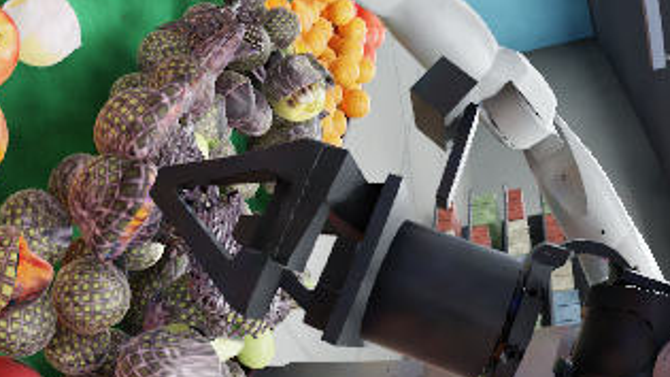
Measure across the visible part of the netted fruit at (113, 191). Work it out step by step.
Actual span ~ 8.5 cm
Edge pixels: (95, 155), (140, 244)
Span in the image = sqrt((140 - 95)**2 + (244 - 155)**2) = 100 px
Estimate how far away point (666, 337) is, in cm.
14.8
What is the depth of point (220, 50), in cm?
54.1
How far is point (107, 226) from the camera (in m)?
0.384
